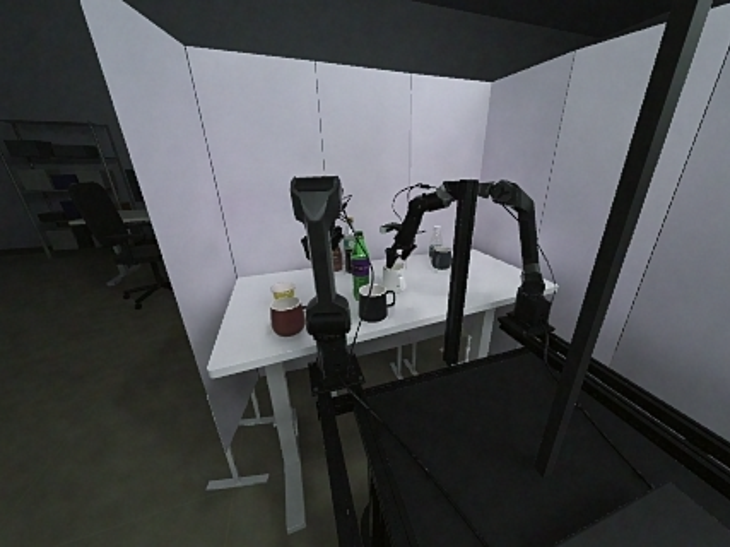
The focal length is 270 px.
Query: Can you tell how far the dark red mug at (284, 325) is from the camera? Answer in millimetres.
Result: about 745 mm
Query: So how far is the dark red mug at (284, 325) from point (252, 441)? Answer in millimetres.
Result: about 966 mm
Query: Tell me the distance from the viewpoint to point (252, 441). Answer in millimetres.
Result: about 1359 mm
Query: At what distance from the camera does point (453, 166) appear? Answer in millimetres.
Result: about 1311 mm
